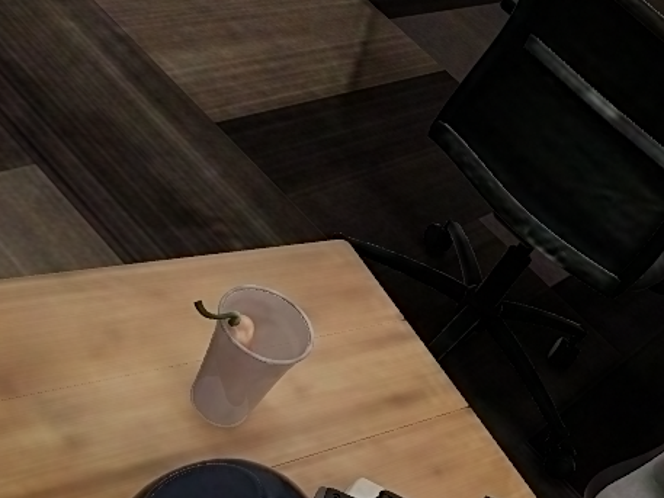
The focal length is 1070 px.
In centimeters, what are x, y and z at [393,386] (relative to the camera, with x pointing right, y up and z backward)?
(7.4, -16.7, -129.7)

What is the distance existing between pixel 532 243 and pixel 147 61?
46.03 inches

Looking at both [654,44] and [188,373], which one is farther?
[654,44]

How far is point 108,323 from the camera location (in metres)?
1.17

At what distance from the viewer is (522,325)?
2436 mm

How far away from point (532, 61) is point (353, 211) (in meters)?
0.82

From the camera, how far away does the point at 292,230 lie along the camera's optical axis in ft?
7.57

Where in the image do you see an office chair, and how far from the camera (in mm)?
(548,111), 1717 mm

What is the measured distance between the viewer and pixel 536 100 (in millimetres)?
1728

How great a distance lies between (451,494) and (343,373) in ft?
0.62

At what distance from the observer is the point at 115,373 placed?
1.12m

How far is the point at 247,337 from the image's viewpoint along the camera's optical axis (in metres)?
1.06

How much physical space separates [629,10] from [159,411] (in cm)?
91.9

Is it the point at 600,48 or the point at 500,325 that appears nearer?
the point at 600,48

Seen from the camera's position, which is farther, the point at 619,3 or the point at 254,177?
the point at 254,177

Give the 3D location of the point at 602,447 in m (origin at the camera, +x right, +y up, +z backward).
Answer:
(0.570, -0.420, -2.247)

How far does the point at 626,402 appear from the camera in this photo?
2.40 m

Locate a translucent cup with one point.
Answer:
[230,370]

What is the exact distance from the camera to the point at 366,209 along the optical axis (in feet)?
8.17
